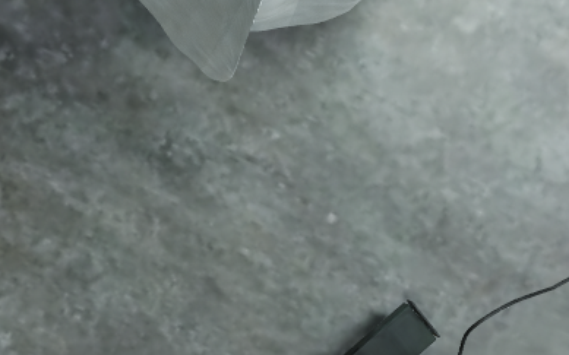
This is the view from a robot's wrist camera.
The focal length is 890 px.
what is distance of the spot at 460,316 to the camera
(Unit: meters)
1.42
Estimate the distance between the camera and the spot at 299,82. (Unit: meters)
1.37
What's the distance to the spot at 353,317 from the camera position in meters?
1.39
distance from camera to the spot at 397,297 in meters?
1.40
